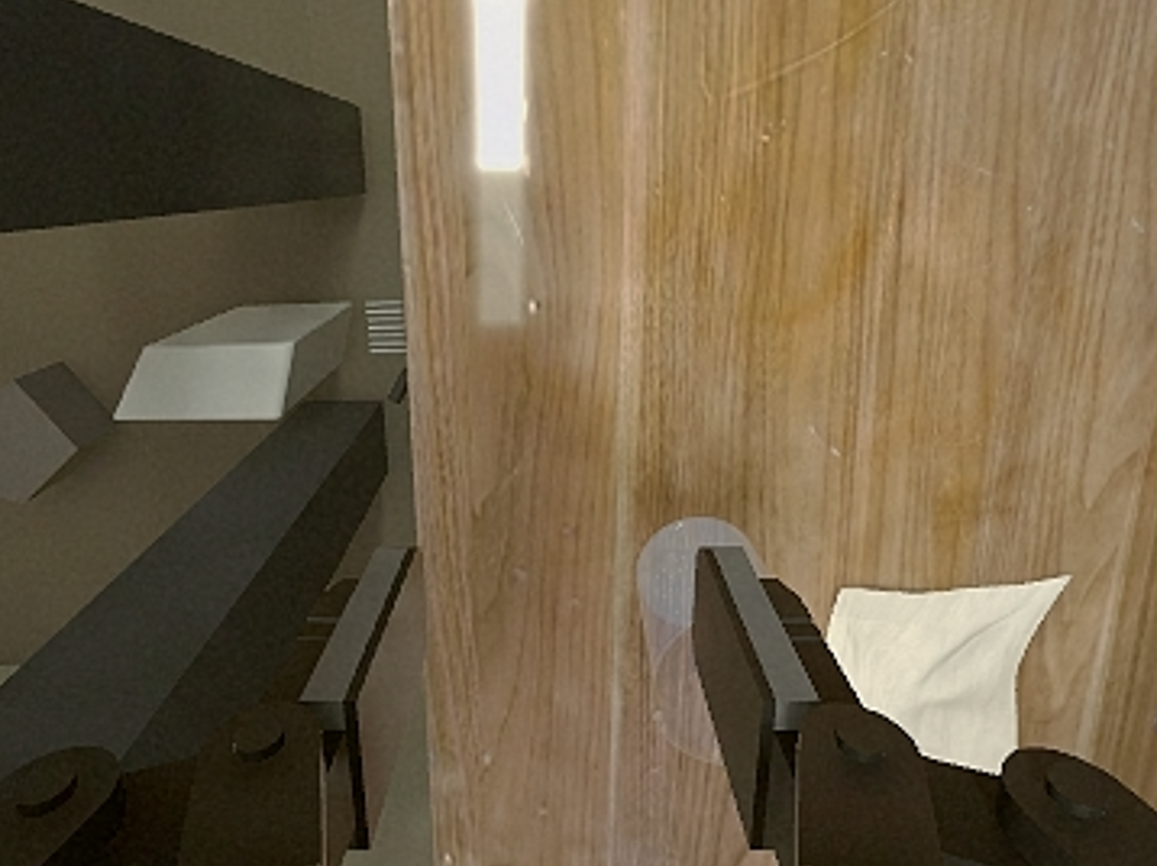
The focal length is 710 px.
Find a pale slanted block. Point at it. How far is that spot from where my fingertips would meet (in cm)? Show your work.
Where the fingertips would meet: pixel (559, 612), depth ~ 11.6 cm
Pale slanted block: pixel (247, 353), depth ~ 93.1 cm
Ahead = object depth - fingertip depth = 93.1 - 11.6 = 81.5 cm
Right of the fingertips ~ -41.0 cm
Down from the fingertips ~ -4.4 cm
Distance = sqrt(ahead**2 + right**2 + down**2) = sqrt(81.5**2 + (-41.0)**2 + (-4.4)**2) = 91.3 cm
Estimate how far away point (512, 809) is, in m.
0.431
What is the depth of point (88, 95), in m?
0.467
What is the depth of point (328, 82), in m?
1.142
